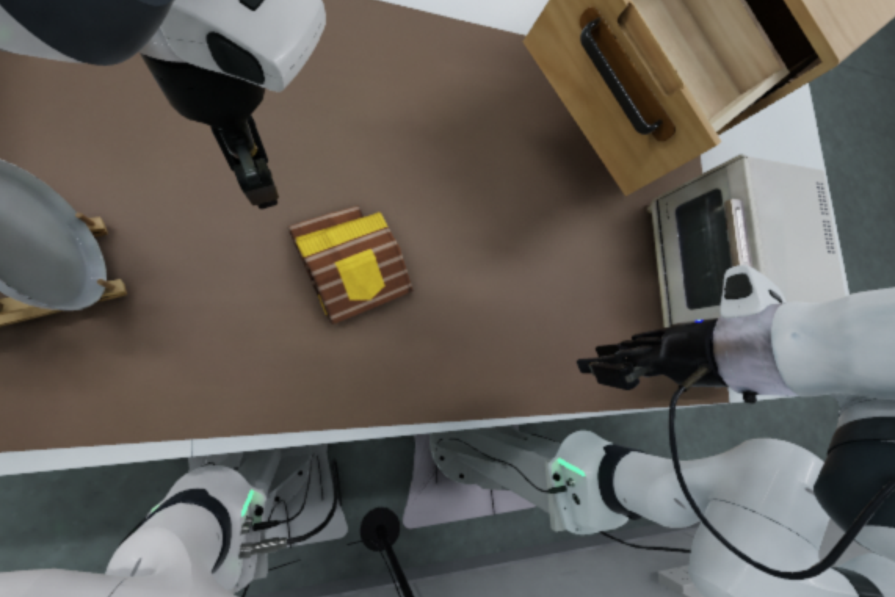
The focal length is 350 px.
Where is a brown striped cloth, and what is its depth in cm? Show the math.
Pixel: (336, 262)
Edges: (332, 213), (373, 306)
Size in pixels = sqrt((373 - 332)**2 + (306 - 213)**2) = 102 px
Real size ~ 17.8 cm
Depth = focal length * real size / size in pixels = 350 * 17.8 / 102 = 61.1 cm
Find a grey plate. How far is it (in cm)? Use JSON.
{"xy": [33, 227], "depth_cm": 44.1}
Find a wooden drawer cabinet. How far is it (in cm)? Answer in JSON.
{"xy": [677, 54], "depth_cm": 59.1}
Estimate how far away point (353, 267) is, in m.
0.583
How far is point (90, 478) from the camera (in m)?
1.107
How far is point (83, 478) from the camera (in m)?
1.104
